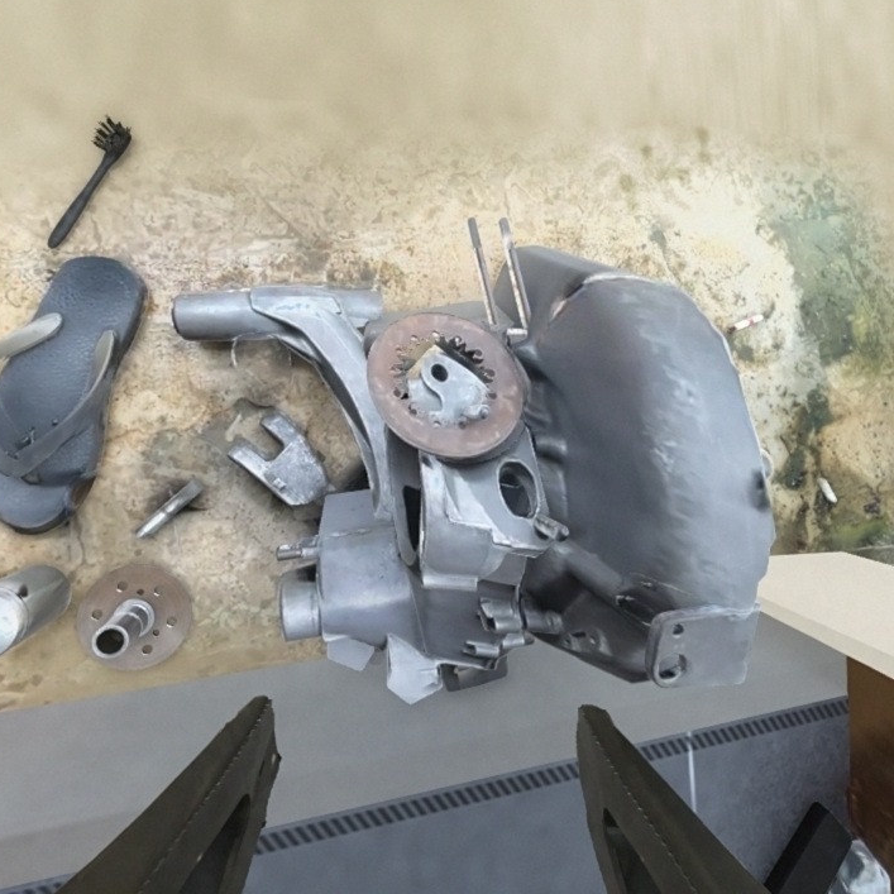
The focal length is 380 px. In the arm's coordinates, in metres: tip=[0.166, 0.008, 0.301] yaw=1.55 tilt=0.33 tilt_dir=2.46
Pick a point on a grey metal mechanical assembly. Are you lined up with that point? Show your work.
Grey metal mechanical assembly: at (439, 570)
Where the gripper would land: (361, 471)
Gap right in the picture ≈ 0.039 m
Gap up in the picture ≈ -0.030 m
Picture right, in the arm's axes = (cos(yaw), sin(yaw)) = (cos(1.55), sin(1.55)) = (0.021, 1.000)
Picture up, in the arm's axes = (-sin(yaw), cos(yaw)) = (-1.000, 0.021)
Move = gap right × picture right + gap up × picture up = 0.039 × (0.021, 1.000) + (-0.030) × (-1.000, 0.021) = (0.031, 0.038) m
Target = tip + move = (0.166, 0.008) + (0.031, 0.038) = (0.197, 0.046) m
Length of the move = √(0.031² + 0.038²) = 0.049 m
Lined up (within 0.02 m)? 0.049 ≥ 0.02, so no
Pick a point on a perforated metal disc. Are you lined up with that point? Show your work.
Perforated metal disc: at (123, 626)
Where the gripper would land: (361, 471)
Gap right in the picture ≈ -0.220 m
Gap up in the picture ≈ -0.130 m
Picture right, in the arm's axes = (cos(yaw), sin(yaw)) = (cos(1.55), sin(1.55)) = (0.021, 1.000)
Picture up, in the arm's axes = (-sin(yaw), cos(yaw)) = (-1.000, 0.021)
Move = gap right × picture right + gap up × picture up = -0.220 × (0.021, 1.000) + (-0.130) × (-1.000, 0.021) = (0.125, -0.223) m
Target = tip + move = (0.166, 0.008) + (0.125, -0.223) = (0.291, -0.215) m
Length of the move = √(0.125² + (-0.223)²) = 0.256 m
Lined up (within 0.02 m)? 0.256 ≥ 0.02, so no
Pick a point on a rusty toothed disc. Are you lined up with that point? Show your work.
Rusty toothed disc: at (411, 329)
Where the gripper would land: (361, 471)
Gap right in the picture ≈ 0.028 m
Gap up in the picture ≈ 0.124 m
Picture right, in the arm's axes = (cos(yaw), sin(yaw)) = (cos(1.55), sin(1.55)) = (0.021, 1.000)
Picture up, in the arm's axes = (-sin(yaw), cos(yaw)) = (-1.000, 0.021)
Move = gap right × picture right + gap up × picture up = 0.028 × (0.021, 1.000) + 0.124 × (-1.000, 0.021) = (-0.123, 0.031) m
Target = tip + move = (0.166, 0.008) + (-0.123, 0.031) = (0.043, 0.039) m
Length of the move = √((-0.123)² + 0.031²) = 0.127 m
Lined up (within 0.02 m)? 0.127 ≥ 0.02, so no
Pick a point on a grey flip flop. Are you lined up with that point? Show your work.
Grey flip flop: at (27, 458)
Where the gripper would land: (361, 471)
Gap right in the picture ≈ -0.294 m
Gap up in the picture ≈ 0.028 m
Picture right, in the arm's axes = (cos(yaw), sin(yaw)) = (cos(1.55), sin(1.55)) = (0.021, 1.000)
Picture up, in the arm's axes = (-sin(yaw), cos(yaw)) = (-1.000, 0.021)
Move = gap right × picture right + gap up × picture up = -0.294 × (0.021, 1.000) + 0.028 × (-1.000, 0.021) = (-0.034, -0.293) m
Target = tip + move = (0.166, 0.008) + (-0.034, -0.293) = (0.132, -0.285) m
Length of the move = √((-0.034)² + (-0.293)²) = 0.295 m
Lined up (within 0.02 m)? 0.295 ≥ 0.02, so no
